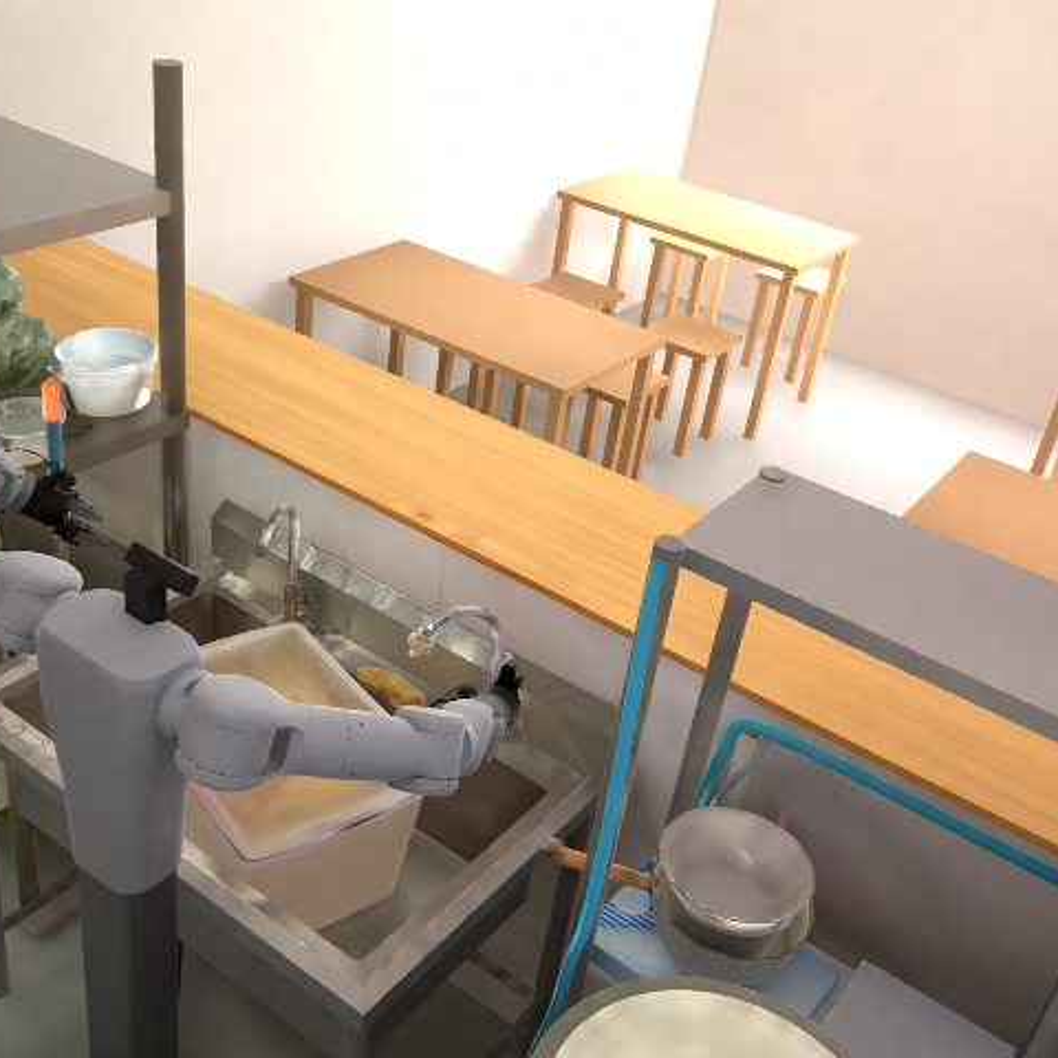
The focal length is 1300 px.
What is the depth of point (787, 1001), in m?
1.903
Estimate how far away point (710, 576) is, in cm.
157.2
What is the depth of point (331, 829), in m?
2.065
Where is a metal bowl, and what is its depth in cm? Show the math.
Position in the image: (724, 849)
Endpoints: (662, 833), (806, 905)
Span in pixels = √((806 - 662)² + (905 - 833)²) = 161 px
Real span ≈ 22.6 cm
Distance = focal length · real span / span in pixels = 1300 · 22.6 / 161 = 182.5 cm
